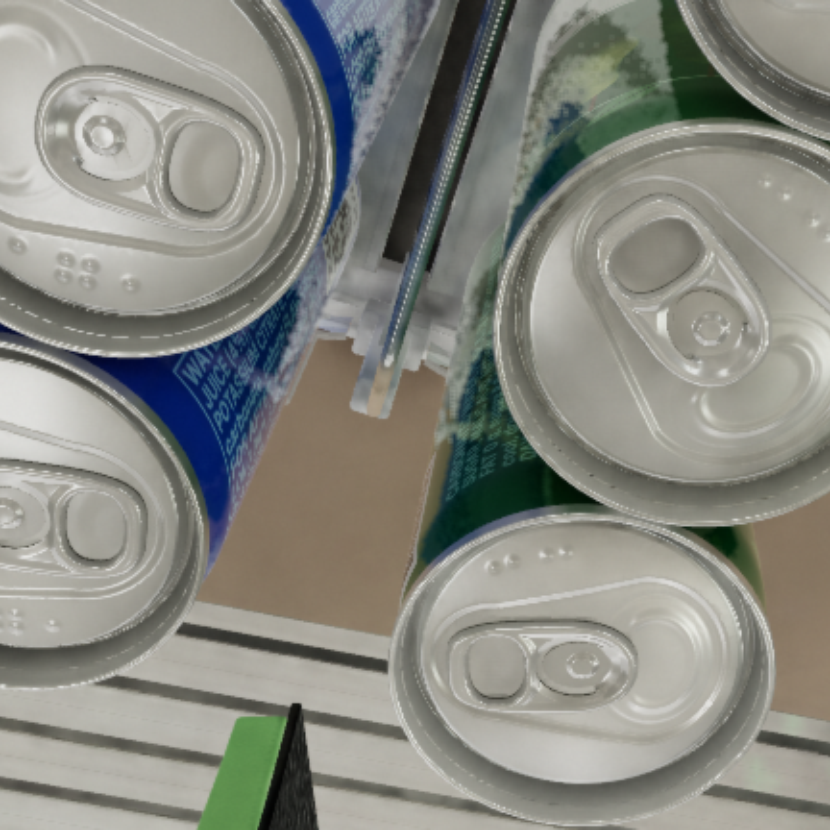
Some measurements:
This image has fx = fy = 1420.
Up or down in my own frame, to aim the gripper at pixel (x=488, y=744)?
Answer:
down
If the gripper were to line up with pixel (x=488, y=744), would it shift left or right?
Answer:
left
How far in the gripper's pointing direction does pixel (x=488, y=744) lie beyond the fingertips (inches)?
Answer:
1.0 inches
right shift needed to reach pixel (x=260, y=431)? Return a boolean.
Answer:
false
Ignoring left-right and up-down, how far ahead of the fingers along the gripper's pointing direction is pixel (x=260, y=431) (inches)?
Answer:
2.0 inches
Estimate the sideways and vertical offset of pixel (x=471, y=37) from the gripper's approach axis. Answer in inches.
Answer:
1.0 inches left, 1.9 inches up
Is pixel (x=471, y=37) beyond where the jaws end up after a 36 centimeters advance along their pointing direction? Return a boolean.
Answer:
false
